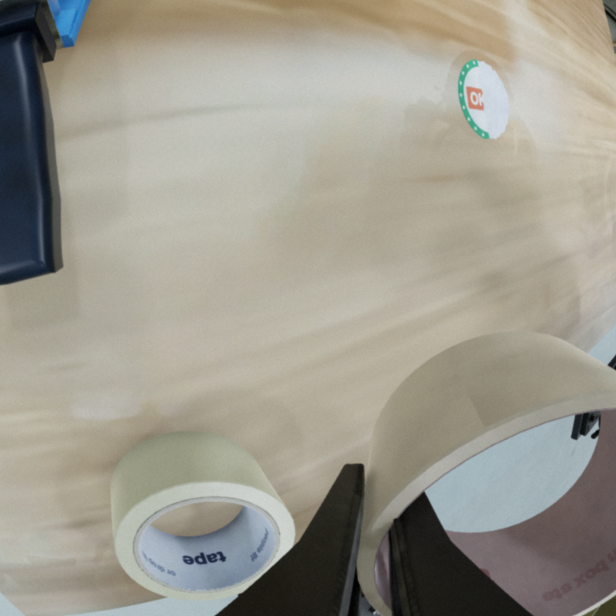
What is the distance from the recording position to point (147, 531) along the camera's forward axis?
19.2cm

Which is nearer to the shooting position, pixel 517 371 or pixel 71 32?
pixel 517 371

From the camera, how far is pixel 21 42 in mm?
84

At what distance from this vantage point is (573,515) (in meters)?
0.089

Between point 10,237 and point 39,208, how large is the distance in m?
0.016

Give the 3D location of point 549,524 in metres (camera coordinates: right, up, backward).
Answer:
(0.078, -0.081, -0.095)

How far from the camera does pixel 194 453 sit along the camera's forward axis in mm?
181

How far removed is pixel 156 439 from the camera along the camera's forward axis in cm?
19.0

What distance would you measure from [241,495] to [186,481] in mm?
28

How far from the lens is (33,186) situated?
4.07 inches

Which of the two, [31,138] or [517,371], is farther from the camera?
[31,138]

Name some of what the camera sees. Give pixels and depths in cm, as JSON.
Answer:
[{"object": "beige tape roll", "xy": [535, 560], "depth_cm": 8.5}, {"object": "cream tape roll", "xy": [162, 484], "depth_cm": 15.5}]

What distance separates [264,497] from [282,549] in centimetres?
4.7

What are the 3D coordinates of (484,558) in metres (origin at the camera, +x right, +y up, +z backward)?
(0.053, -0.088, -0.096)

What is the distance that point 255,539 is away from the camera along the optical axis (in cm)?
20.2

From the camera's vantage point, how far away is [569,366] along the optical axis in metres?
0.062

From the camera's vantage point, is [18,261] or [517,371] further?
[18,261]

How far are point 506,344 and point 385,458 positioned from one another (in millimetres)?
41
